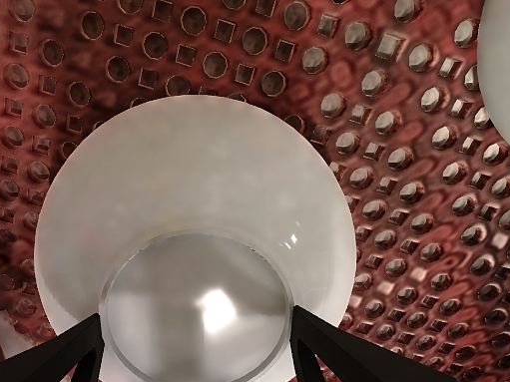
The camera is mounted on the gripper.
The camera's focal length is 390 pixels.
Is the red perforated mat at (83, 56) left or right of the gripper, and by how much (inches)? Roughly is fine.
Left 2 inches

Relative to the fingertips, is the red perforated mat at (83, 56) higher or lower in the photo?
Higher

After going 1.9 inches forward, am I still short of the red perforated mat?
Yes

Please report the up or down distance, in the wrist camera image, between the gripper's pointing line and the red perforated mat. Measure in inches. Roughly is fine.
Up 4 inches

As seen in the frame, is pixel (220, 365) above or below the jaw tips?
Below

